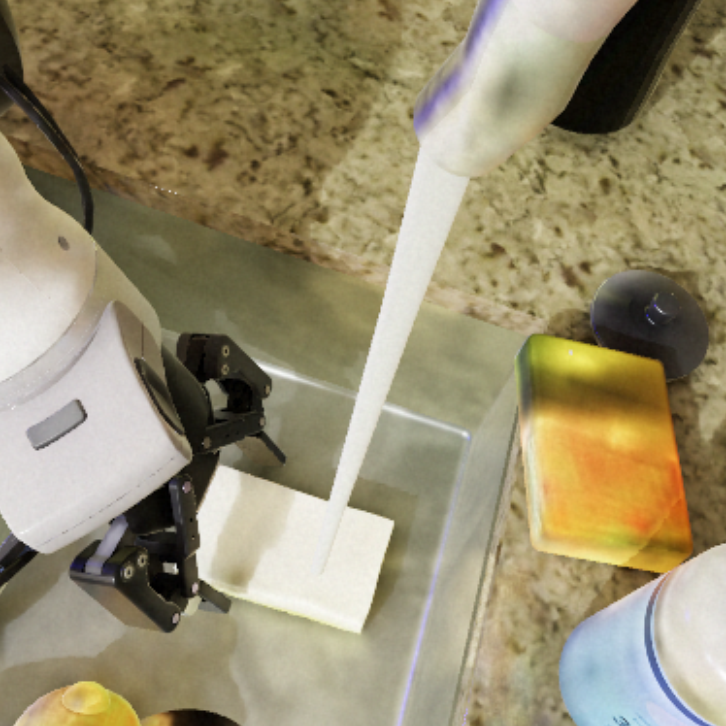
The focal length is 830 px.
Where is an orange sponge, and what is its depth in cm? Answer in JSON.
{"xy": [633, 486], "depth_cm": 37.7}
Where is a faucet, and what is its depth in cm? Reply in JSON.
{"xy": [542, 30], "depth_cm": 13.4}
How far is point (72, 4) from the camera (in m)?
0.456
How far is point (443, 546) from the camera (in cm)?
53.2
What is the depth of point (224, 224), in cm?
43.0
